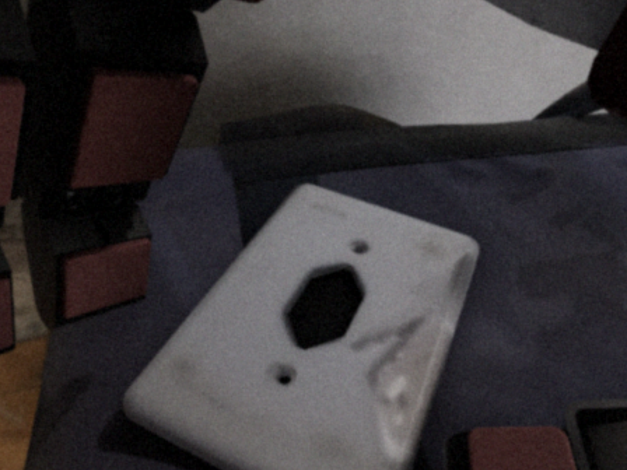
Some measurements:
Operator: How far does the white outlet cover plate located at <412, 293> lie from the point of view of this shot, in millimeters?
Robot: 161 millimeters
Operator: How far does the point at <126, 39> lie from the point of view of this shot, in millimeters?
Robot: 89 millimeters
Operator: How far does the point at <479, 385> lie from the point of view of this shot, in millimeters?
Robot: 143 millimeters
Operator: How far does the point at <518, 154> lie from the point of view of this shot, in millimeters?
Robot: 237 millimeters
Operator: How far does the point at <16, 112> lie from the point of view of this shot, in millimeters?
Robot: 80 millimeters
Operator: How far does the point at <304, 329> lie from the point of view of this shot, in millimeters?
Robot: 154 millimeters
